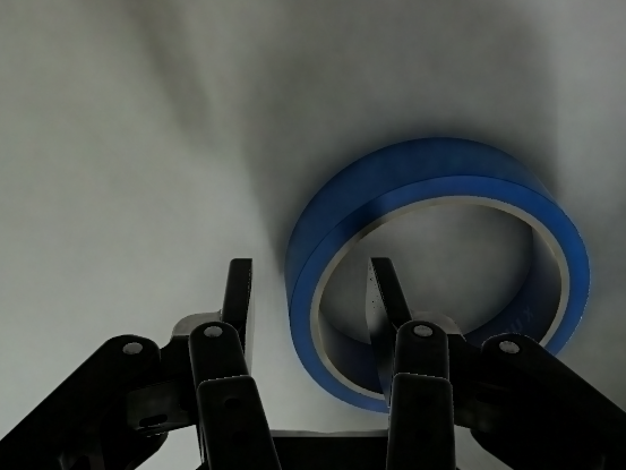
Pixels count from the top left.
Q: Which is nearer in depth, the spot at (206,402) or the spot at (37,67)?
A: The spot at (206,402).
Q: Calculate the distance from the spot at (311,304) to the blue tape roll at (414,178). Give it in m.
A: 0.050 m.
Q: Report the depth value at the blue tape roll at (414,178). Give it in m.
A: 0.176 m.
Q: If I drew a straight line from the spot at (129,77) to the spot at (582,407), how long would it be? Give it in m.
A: 0.141 m.
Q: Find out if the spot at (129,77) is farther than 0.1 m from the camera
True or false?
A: True.
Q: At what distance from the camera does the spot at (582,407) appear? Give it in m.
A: 0.130 m.
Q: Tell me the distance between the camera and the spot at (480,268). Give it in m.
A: 0.224 m.
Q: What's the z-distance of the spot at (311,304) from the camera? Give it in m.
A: 0.195 m.
